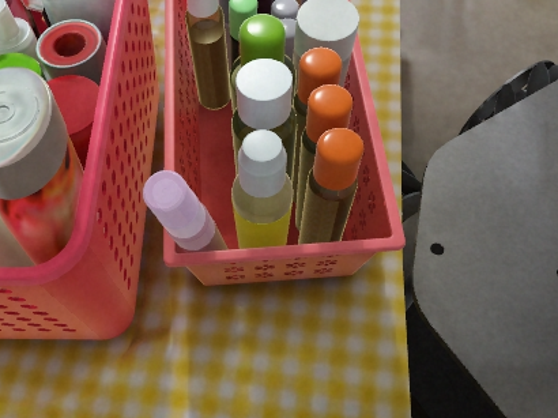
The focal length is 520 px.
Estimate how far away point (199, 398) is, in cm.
31.9
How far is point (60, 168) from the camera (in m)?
0.200
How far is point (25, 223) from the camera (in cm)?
19.6
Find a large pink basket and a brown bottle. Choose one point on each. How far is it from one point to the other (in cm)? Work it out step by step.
Large pink basket: pixel (106, 286), depth ≈ 27.0 cm
Brown bottle: pixel (214, 74), depth ≈ 38.0 cm
Offset across the image ≈ 15.7 cm
Depth offset = 38.0 - 27.0 = 11.0 cm
Total distance = √(offset across the image² + depth offset²) = √(15.7² + 11.0²) = 19.2 cm
